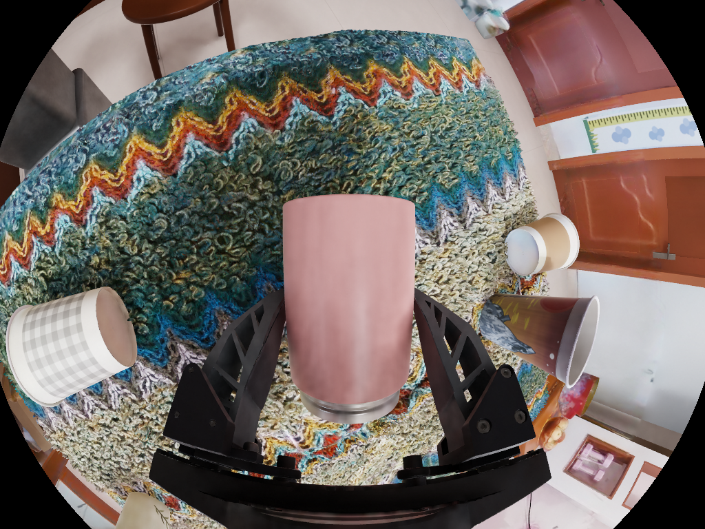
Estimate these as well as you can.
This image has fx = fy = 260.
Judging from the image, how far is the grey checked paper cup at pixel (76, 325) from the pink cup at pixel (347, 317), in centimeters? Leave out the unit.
15.3
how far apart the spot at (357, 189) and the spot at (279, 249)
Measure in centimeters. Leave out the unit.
7.5
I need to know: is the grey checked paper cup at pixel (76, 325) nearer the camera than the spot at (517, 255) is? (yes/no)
Yes.
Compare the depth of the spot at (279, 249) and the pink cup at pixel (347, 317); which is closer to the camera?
pink cup at pixel (347, 317)
